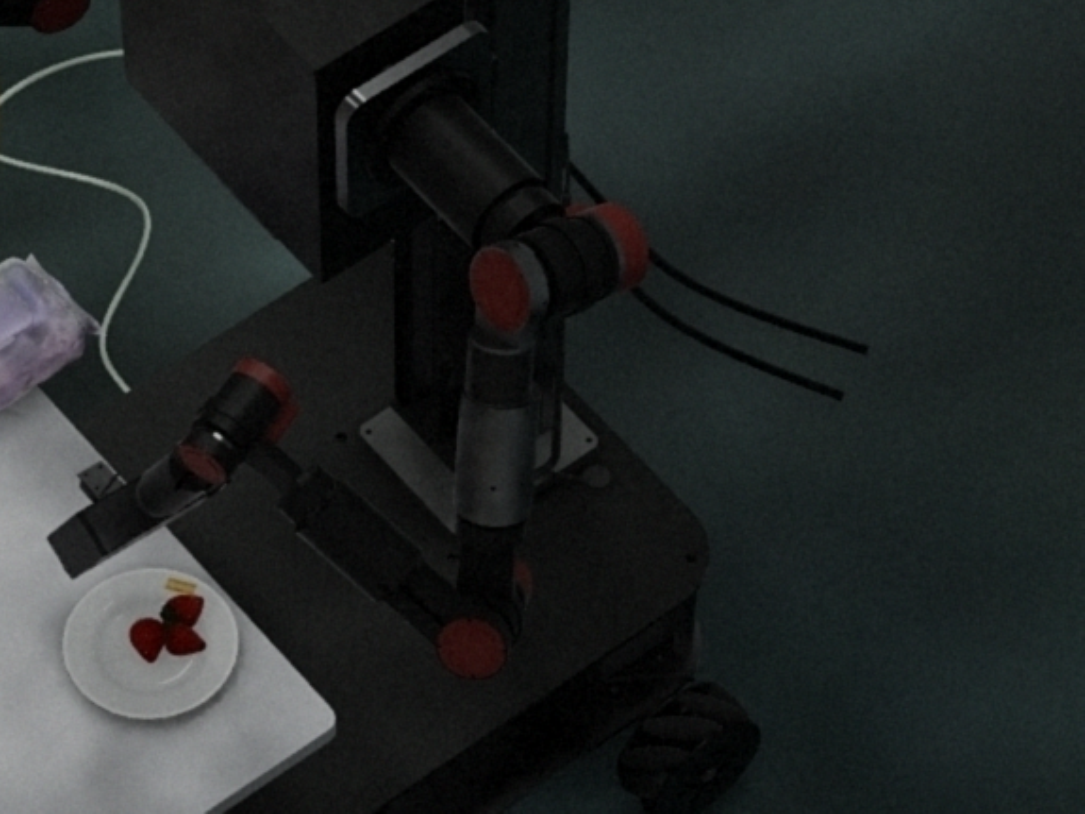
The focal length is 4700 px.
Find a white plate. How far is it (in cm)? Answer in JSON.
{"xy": [91, 656], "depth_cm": 418.3}
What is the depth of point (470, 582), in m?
3.971
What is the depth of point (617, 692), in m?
4.874
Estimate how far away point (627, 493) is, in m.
4.810
